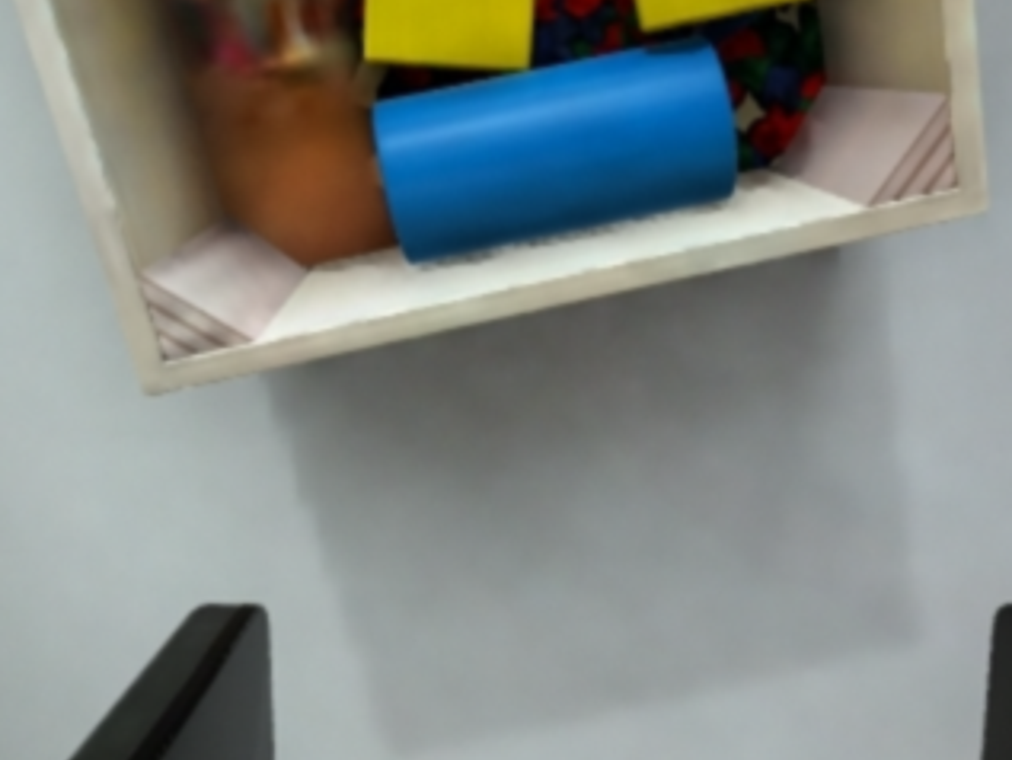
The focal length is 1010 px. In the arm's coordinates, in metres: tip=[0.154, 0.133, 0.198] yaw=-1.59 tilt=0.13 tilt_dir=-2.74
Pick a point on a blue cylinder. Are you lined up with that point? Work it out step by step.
Blue cylinder: pixel (672, 97)
Spot straight below the gripper: (544, 360)
Gap right in the picture ≈ 0.018 m
Gap up in the picture ≈ 0.057 m
Picture right, in the arm's axes = (cos(yaw), sin(yaw)) = (cos(-1.59), sin(-1.59)) = (-0.019, -1.000)
Picture up, in the arm's axes = (-sin(yaw), cos(yaw)) = (1.000, -0.019)
Move = gap right * picture right + gap up * picture up = 0.018 * (-0.019, -1.000) + 0.057 * (1.000, -0.019) = (0.057, -0.019) m
Target = tip + move = (0.154, 0.133) + (0.057, -0.019) = (0.211, 0.114) m
Length of the move = sqrt(0.057^2 + (-0.019)^2) = 0.060 m
Lined up (within 0.02 m)? 0.060 >= 0.02, so no
